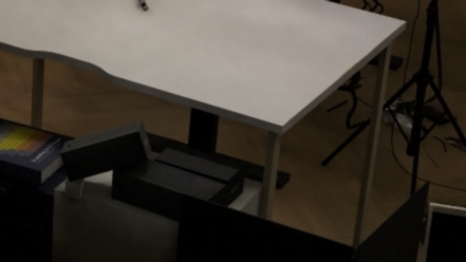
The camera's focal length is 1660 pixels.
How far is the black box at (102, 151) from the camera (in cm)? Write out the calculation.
Real size ≈ 20.9 cm
Endpoints: (63, 162), (147, 139)
Size in pixels = √((147 - 63)² + (162 - 139)²) = 87 px
Distance = focal length × real size / size in pixels = 1660 × 20.9 / 87 = 398.8 cm
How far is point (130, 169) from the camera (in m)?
3.943
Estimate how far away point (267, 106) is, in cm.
401.7
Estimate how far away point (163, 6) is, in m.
4.532
